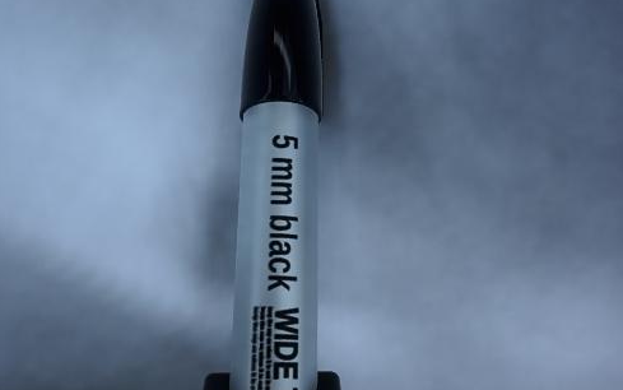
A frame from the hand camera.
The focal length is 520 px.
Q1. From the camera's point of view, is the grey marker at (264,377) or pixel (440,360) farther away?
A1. Pixel (440,360), I'd say.

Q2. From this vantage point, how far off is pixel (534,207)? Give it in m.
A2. It's 0.175 meters away.

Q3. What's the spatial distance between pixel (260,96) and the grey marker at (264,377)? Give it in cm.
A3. Just about 6.9 centimeters.

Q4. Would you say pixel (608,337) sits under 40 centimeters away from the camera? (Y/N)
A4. Y

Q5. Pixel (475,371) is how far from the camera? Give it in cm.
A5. About 18.0 centimeters from the camera.

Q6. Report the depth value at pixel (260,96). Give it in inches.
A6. Maybe 5.3 inches.

